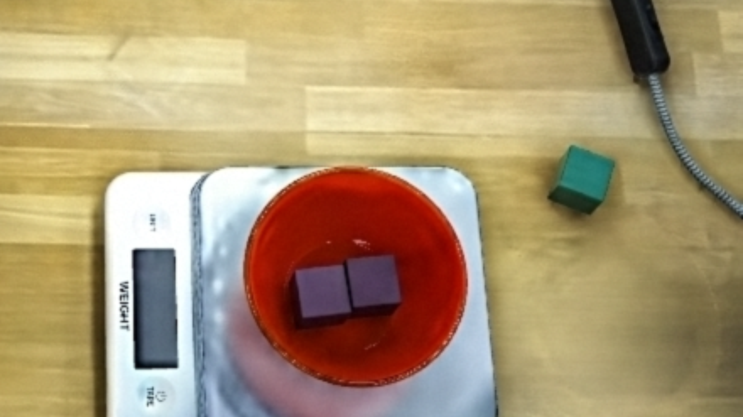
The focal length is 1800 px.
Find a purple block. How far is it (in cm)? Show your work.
Position in the image: (321, 287)
Edges: (316, 266), (323, 327)
Size in the image = √((323 - 316)² + (327 - 266)²) = 61 px
True size ≈ 3.2 cm
Distance from the camera = focal length · true size / size in the image = 1800 · 3.2 / 61 = 94.4 cm
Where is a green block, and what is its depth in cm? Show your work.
Position in the image: (580, 171)
Edges: (572, 207), (590, 152)
Size in the image = √((590 - 572)² + (207 - 152)²) = 58 px
True size ≈ 3.3 cm
Distance from the camera = focal length · true size / size in the image = 1800 · 3.3 / 58 = 102.4 cm
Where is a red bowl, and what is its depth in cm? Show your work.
Position in the image: (365, 355)
Edges: (243, 277), (467, 277)
Size in the image = 467 - 243 = 224 px
True size ≈ 11.2 cm
Distance from the camera = focal length · true size / size in the image = 1800 · 11.2 / 224 = 90.0 cm
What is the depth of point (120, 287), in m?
0.935
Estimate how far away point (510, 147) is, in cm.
100.5
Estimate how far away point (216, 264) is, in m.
0.937
